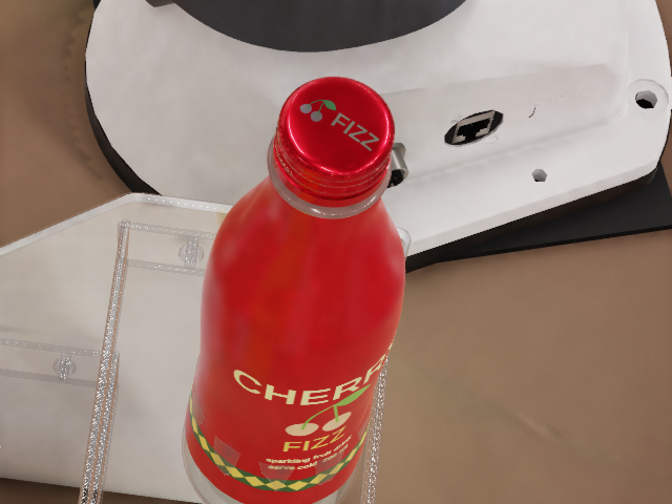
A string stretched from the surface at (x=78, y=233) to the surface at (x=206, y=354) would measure 0.110 m.
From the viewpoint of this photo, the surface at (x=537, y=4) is 0.949 m away.
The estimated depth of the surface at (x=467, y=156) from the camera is 0.998 m.
